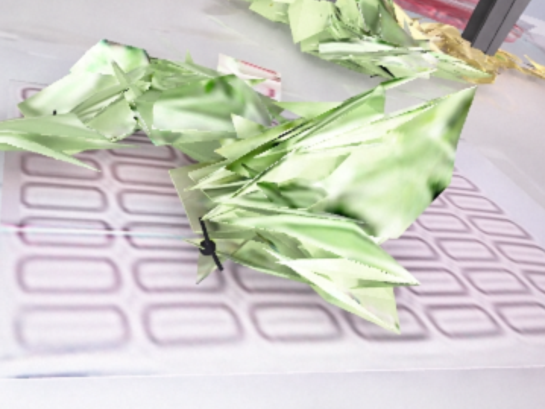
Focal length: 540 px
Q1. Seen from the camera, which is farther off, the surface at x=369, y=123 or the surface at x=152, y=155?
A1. The surface at x=152, y=155.

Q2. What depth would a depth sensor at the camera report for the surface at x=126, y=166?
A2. 15.5cm.

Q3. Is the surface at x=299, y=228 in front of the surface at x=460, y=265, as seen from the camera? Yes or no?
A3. Yes.

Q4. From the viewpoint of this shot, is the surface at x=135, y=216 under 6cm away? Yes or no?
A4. No.

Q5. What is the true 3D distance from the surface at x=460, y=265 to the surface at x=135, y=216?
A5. 9.8cm.

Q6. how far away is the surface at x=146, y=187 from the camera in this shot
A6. 15.0cm.

